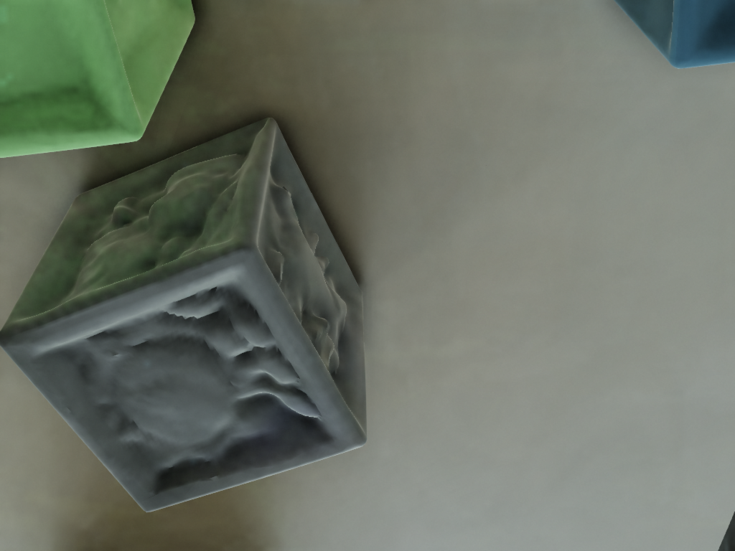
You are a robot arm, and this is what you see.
The estimated depth of point 59,101 from the camera is 13 centimetres.
Point 685,182 appears at a camera distance of 20 centimetres.
The grey block @ 194,361 sits 16 centimetres from the camera.
The depth of point 573,348 is 23 centimetres.
Along the camera's viewing axis, point 698,59 is 13 centimetres out.
Point 409,21 has a depth from the camera of 18 centimetres.
